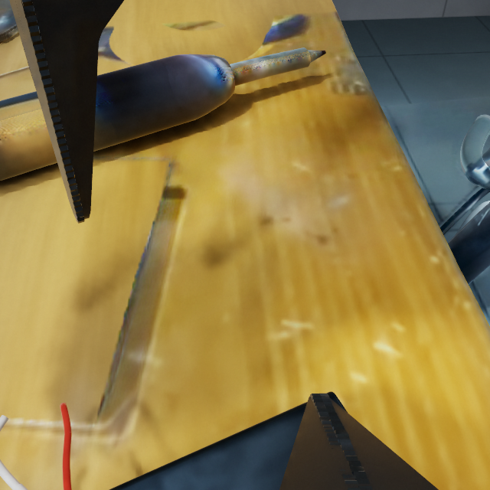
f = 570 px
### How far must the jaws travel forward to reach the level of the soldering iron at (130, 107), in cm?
Around 10.3 centimetres.

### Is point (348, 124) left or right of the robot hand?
Right.

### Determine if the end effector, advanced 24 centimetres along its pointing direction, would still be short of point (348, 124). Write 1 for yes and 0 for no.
0

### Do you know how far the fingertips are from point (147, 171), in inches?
Around 4.3 inches.

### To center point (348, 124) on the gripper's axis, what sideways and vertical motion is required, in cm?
Right: 2.5 centimetres, up: 3.2 centimetres.

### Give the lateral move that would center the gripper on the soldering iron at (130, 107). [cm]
Left: 4.2 centimetres.

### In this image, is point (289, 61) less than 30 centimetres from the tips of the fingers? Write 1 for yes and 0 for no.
1

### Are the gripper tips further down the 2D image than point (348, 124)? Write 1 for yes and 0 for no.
1.

